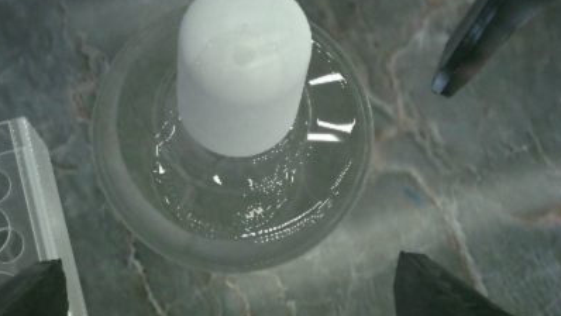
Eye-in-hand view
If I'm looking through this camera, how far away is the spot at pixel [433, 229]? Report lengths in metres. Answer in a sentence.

From the lens, the spot at pixel [433, 229] is about 0.256 metres away.

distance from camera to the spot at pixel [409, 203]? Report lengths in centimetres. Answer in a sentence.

The range from the camera to the spot at pixel [409, 203] is 25.8 centimetres.

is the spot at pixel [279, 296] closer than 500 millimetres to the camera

Yep.

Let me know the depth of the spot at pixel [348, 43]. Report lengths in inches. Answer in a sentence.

In this image, the depth of the spot at pixel [348, 43] is roughly 10.6 inches.

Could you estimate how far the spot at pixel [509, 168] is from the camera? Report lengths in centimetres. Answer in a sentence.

From the lens, the spot at pixel [509, 168] is about 26.4 centimetres away.

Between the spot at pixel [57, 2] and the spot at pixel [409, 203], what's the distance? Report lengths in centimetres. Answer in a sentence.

The real-world distance between the spot at pixel [57, 2] and the spot at pixel [409, 203] is approximately 13.6 centimetres.

